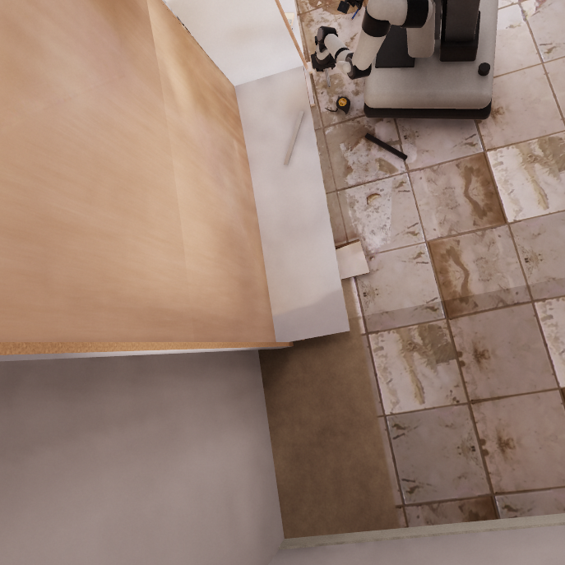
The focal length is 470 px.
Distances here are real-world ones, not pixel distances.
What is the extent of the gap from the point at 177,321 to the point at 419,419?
1.04 m

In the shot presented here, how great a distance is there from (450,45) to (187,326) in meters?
1.33

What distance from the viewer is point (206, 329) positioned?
1.28 m

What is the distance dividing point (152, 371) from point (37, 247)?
519 mm

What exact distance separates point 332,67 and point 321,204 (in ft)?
1.98

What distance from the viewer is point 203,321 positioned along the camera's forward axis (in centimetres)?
127.4

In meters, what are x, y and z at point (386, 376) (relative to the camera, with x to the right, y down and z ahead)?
(0.391, 0.346, 1.783)

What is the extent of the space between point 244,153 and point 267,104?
0.26 meters

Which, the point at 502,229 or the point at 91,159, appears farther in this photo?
the point at 502,229

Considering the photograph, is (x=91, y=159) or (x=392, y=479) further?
(x=392, y=479)

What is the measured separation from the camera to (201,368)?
1.44m

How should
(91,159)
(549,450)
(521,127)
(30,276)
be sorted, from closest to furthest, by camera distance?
1. (30,276)
2. (91,159)
3. (549,450)
4. (521,127)

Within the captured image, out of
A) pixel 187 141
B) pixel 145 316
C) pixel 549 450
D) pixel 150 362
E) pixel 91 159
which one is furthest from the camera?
pixel 549 450

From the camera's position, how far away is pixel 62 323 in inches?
30.65

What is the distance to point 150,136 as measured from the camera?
1.19 meters

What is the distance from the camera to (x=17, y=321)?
27.38 inches

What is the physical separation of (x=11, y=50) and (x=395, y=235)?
1412 mm

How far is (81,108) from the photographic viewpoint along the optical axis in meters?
0.93

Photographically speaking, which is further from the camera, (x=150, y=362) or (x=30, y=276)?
(x=150, y=362)

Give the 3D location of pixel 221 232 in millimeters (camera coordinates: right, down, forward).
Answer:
(-199, -168, 1521)

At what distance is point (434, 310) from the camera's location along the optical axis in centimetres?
175.8

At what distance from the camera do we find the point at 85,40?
996mm

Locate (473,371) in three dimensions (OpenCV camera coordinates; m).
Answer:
(0.689, 0.315, 1.696)
